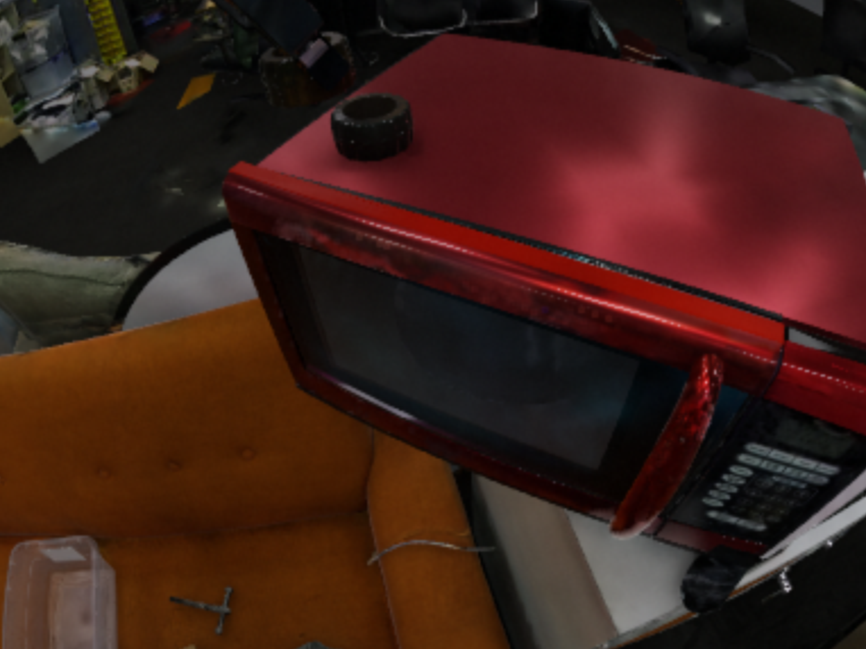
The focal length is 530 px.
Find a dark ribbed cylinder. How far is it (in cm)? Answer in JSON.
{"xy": [375, 114], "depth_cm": 39.6}
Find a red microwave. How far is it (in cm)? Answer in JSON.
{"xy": [574, 259], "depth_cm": 28.3}
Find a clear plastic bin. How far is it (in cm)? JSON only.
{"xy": [39, 591], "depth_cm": 85.7}
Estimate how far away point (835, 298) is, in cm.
24.6
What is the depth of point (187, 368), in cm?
92.7
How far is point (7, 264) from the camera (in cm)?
100.6
